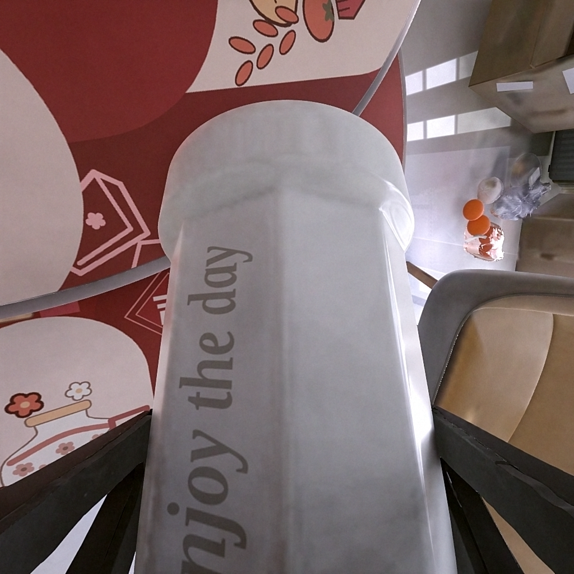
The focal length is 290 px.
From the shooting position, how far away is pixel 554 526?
0.141 feet

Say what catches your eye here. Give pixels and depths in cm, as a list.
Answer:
- white cup (237, 429): 5.4 cm

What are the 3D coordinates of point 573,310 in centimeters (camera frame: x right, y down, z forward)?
(31.9, 2.7, 32.8)

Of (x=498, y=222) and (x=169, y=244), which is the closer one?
(x=169, y=244)

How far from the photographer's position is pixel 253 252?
0.220 feet

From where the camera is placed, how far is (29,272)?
0.131m

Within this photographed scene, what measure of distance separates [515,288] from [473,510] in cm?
36.8

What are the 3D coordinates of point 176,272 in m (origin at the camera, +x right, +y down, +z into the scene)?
(-0.030, -0.004, 0.079)

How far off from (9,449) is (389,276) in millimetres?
267

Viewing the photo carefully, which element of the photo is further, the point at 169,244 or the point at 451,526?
the point at 169,244

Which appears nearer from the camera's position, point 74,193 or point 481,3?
point 74,193

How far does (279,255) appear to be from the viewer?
64 mm

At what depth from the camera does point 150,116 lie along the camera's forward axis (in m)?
0.137

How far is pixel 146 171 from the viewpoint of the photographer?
14.3 cm

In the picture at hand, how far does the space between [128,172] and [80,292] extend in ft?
0.206

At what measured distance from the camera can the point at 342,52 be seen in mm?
177

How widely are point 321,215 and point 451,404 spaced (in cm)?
47.5

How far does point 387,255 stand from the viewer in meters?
0.074
